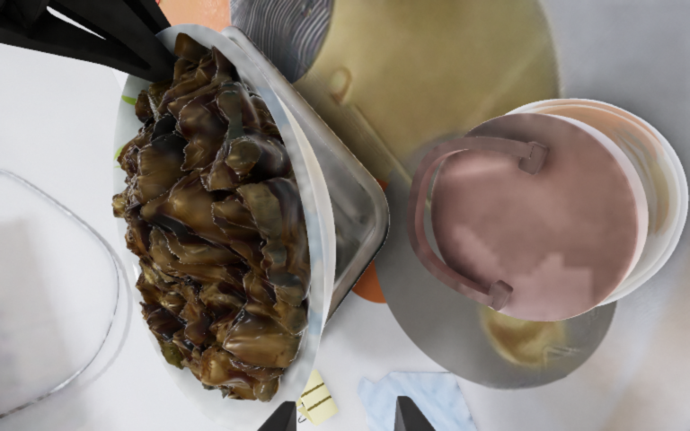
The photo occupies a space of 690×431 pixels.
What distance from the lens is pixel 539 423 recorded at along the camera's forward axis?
1.038 ft

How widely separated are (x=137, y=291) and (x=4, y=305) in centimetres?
51.6

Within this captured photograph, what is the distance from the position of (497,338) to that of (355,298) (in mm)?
146

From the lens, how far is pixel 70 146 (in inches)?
33.59

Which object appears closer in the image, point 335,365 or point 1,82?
point 335,365

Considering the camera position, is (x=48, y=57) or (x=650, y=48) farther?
(x=48, y=57)

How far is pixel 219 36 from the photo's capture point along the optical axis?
161 mm

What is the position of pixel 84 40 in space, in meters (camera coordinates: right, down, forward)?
(-0.115, -0.077, 0.197)

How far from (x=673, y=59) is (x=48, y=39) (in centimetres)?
29.7

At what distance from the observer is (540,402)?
313mm

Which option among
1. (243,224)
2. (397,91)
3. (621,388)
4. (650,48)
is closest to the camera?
(243,224)

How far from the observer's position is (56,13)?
3.562 feet

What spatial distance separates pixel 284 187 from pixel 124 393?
0.618 metres

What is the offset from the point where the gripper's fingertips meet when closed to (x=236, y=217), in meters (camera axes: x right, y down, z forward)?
(-0.036, -0.048, 0.040)

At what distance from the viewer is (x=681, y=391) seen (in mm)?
251

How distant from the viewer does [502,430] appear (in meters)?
0.339

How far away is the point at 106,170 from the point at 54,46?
2.437ft

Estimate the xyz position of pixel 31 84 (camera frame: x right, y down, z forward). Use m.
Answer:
(-0.636, -0.266, 0.908)

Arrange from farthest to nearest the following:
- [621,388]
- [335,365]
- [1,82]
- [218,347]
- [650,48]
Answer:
[1,82]
[335,365]
[621,388]
[650,48]
[218,347]

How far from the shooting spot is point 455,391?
361 mm

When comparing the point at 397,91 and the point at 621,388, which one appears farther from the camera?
the point at 397,91

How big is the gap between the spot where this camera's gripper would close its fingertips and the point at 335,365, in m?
0.382

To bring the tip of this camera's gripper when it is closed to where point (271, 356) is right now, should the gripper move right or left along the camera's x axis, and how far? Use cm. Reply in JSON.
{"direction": "left", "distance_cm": 2.9}

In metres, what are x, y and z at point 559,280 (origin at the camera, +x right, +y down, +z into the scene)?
(0.090, 0.027, 0.188)

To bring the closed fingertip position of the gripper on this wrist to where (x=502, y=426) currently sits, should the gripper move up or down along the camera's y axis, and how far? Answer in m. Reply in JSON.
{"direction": "down", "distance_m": 0.110}

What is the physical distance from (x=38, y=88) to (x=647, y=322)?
1.080 meters

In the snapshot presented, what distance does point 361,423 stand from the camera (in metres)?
0.459
